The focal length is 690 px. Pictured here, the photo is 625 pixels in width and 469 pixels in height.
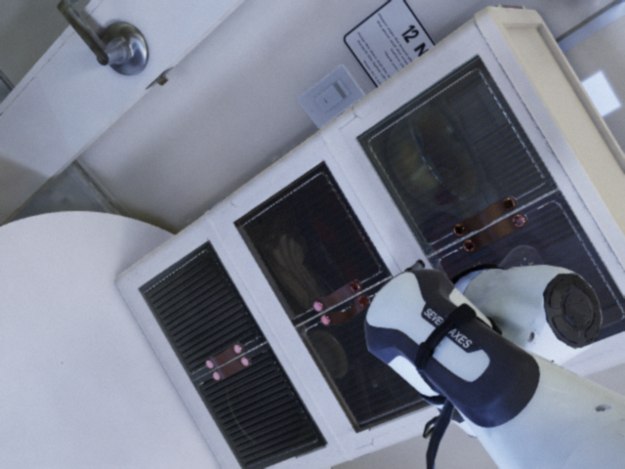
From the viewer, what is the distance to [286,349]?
3.700ft

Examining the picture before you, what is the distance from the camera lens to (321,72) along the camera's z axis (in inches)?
49.63

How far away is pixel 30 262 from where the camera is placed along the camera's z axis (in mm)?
1177

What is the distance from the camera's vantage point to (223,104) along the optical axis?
136.1cm

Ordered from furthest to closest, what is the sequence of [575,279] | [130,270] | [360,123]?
1. [130,270]
2. [360,123]
3. [575,279]

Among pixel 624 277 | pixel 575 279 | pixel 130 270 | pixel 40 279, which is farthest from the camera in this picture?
pixel 130 270

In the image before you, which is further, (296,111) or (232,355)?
(296,111)

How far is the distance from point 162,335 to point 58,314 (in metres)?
0.188

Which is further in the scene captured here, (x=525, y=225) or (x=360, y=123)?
(x=360, y=123)

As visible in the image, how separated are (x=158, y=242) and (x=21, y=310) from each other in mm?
351

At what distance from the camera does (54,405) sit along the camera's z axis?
1.090 metres

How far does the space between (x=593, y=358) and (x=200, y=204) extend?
88.4 centimetres

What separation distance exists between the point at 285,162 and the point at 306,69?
303 mm

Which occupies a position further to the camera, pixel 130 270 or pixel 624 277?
pixel 130 270

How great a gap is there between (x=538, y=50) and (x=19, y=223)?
0.893m

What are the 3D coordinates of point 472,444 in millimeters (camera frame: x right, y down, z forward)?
(354, 465, 1532)

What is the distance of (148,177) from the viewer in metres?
1.508

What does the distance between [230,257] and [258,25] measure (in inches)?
17.28

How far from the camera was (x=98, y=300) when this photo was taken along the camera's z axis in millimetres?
1243

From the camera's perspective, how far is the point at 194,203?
1497mm

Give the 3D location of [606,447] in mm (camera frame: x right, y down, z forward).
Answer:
(167, 121, 392)

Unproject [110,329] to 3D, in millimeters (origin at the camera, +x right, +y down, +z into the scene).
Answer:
(-361, 170, 1235)

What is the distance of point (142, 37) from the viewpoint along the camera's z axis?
1172mm
